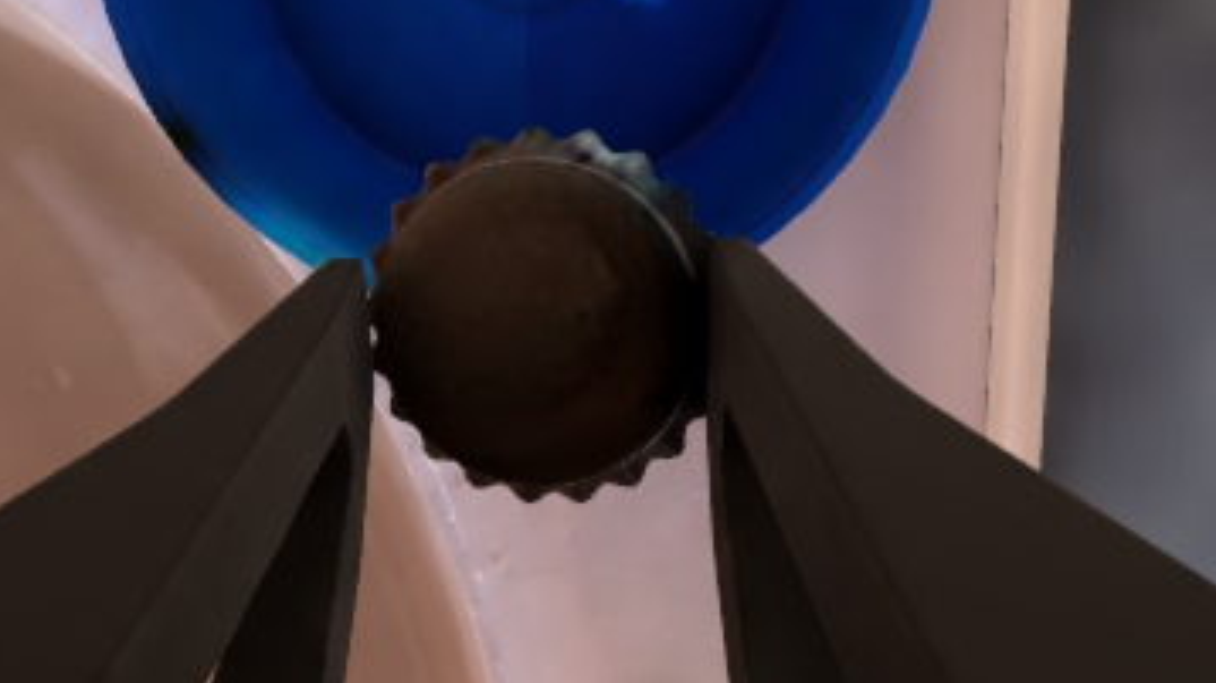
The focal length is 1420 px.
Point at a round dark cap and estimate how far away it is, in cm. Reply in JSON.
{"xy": [521, 314], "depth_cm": 11.9}
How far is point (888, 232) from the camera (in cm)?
22.2
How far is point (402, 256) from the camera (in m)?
0.121
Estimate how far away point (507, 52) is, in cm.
21.8
